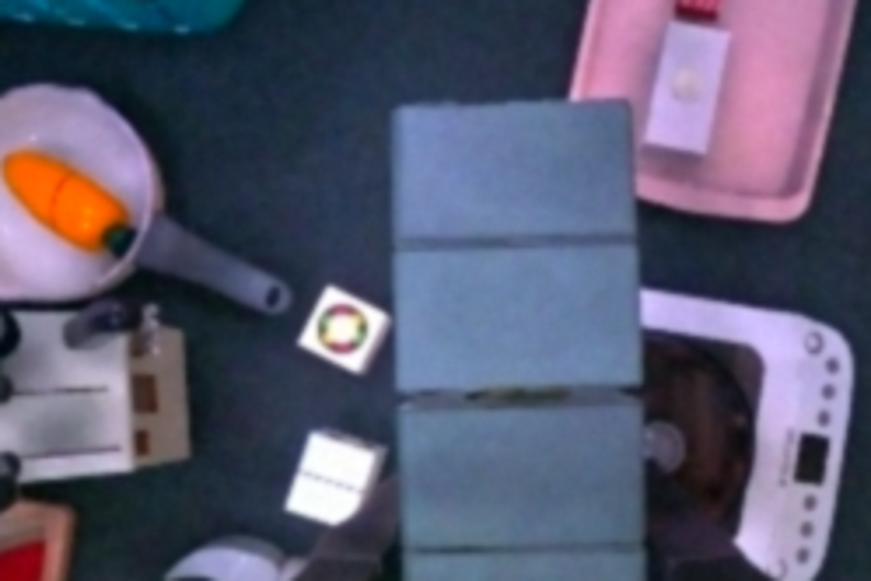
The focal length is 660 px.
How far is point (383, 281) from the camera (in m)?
0.40
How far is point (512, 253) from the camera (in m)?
0.10
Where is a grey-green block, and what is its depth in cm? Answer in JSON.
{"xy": [487, 463], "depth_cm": 9.8}
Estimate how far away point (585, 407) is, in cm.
9.8
